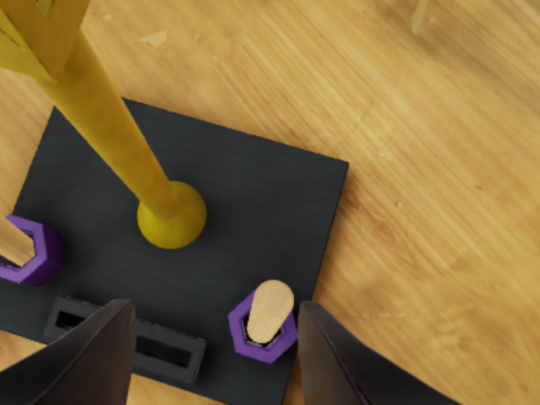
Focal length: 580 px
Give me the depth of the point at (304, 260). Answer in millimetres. Around 263 mm
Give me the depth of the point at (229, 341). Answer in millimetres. Around 255 mm
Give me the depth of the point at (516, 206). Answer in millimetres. Around 284 mm
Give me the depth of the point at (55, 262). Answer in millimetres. Around 246 mm
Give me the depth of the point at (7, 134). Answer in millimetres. Around 284 mm
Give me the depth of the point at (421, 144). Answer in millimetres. Around 289 mm
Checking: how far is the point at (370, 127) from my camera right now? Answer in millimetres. Around 290 mm
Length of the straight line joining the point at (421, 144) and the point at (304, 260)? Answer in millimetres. Around 84 mm
